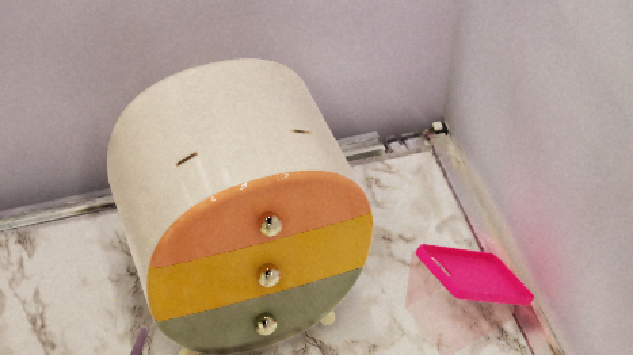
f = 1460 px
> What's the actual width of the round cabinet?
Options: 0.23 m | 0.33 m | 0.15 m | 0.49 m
0.23 m
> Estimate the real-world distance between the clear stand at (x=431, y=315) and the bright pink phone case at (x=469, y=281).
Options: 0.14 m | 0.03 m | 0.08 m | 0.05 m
0.05 m
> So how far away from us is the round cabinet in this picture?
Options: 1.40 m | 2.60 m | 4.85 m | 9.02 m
1.40 m
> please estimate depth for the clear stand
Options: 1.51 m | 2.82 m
1.51 m
